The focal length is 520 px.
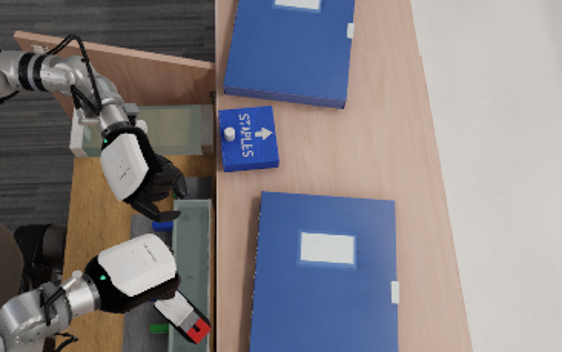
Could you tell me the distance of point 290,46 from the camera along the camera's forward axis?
1.02m

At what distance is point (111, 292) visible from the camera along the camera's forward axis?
26.38 inches

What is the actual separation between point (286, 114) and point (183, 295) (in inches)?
15.16

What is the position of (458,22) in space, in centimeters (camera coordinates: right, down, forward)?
(42.8, -37.1, 127.3)

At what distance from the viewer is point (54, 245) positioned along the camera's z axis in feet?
3.54

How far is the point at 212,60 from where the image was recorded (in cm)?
208.5

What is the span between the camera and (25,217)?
1.81 m

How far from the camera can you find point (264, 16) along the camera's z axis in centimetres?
104.1

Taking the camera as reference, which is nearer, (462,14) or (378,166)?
(378,166)

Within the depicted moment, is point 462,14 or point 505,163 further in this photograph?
point 462,14

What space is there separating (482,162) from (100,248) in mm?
813

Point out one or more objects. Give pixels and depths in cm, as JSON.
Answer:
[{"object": "cartridge", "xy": [181, 312], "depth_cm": 84.7}, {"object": "blue folder", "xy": [283, 31], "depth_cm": 102.9}]

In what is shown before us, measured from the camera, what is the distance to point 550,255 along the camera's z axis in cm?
106.3

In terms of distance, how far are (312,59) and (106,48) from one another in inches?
16.65

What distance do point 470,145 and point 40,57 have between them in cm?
86.8

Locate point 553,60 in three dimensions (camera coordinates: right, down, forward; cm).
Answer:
(64.1, -27.1, 124.3)

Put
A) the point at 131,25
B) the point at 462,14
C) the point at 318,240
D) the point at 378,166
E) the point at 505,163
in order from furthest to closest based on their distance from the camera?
the point at 131,25, the point at 462,14, the point at 505,163, the point at 378,166, the point at 318,240

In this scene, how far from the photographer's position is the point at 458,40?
49.33 inches
